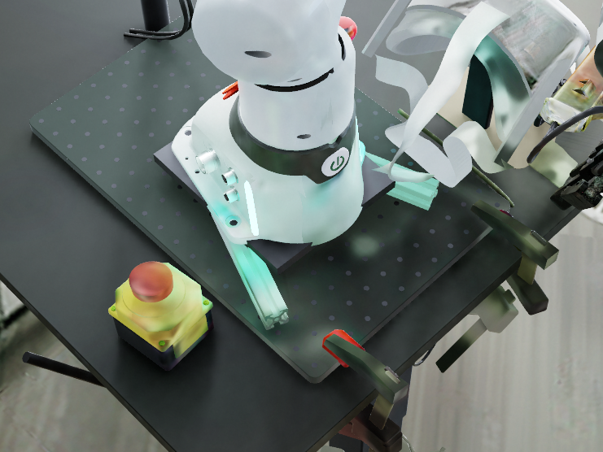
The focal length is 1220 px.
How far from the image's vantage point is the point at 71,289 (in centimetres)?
128.0

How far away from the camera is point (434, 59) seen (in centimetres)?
146.1

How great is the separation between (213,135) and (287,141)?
129 mm

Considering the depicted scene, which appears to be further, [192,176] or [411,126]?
[192,176]

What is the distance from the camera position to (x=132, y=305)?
1181 mm

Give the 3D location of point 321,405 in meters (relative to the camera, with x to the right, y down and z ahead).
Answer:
(0.020, 0.176, 1.199)

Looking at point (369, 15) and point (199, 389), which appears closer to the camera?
point (199, 389)

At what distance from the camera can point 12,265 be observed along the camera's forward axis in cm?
129.9

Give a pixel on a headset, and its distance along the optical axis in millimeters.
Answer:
(510, 33), 1199 millimeters

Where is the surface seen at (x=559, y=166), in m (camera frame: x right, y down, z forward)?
(0.288, -0.067, 1.362)

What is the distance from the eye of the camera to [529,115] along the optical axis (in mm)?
1212

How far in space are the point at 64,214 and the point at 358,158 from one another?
1.084ft

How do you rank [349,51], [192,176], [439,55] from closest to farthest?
[349,51] < [192,176] < [439,55]

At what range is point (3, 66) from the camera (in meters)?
1.465

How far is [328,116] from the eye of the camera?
3.683 feet

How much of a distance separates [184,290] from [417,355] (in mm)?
248

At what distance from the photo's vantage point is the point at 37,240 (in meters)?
1.317

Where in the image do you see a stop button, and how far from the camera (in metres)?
(176, 315), 1.178 metres

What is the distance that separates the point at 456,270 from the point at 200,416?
0.311 m
